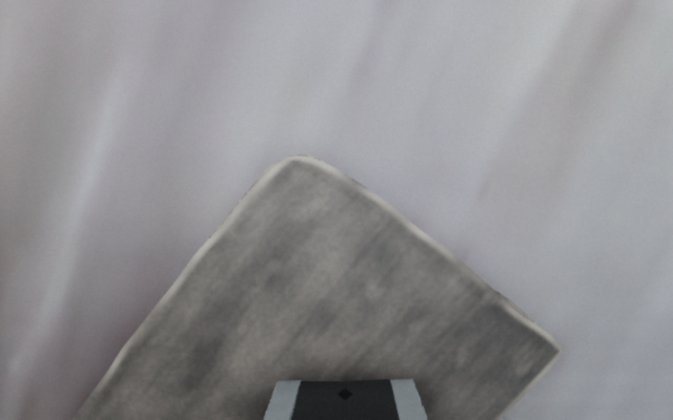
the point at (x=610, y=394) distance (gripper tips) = 62 millimetres
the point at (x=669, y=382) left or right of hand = right
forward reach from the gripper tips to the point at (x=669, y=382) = 5 millimetres
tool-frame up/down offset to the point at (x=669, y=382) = 4 millimetres up
